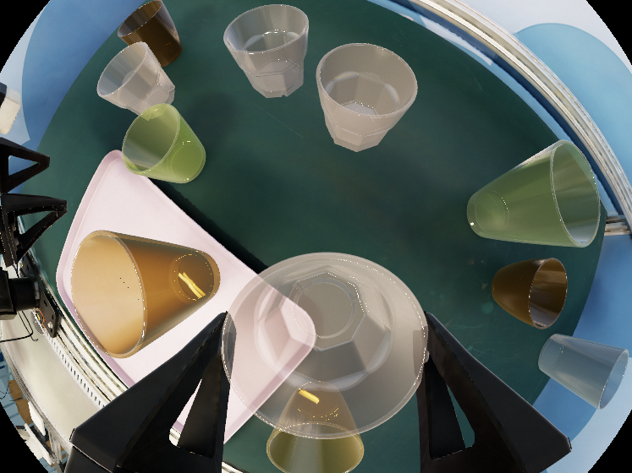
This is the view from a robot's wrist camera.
Find out if the tall green glass near 566,181 is farther than 30 cm from the camera
Yes or no?
=> No
Say how far the tall green glass near 566,181 is from the surface at 272,130.
=> 31.1 cm
More than 8.9 cm between the camera and the tall pale blue glass near 561,366? Yes or no?
=> Yes
Would you say the clear glass near 349,341 lies more than 20 cm from where the camera is? Yes or no?
=> No
Guess how far the small green glass near 162,144 is from the lens.
=> 23.8 cm
What is the distance between the camera and the surface at 212,242?
=> 24.7 cm
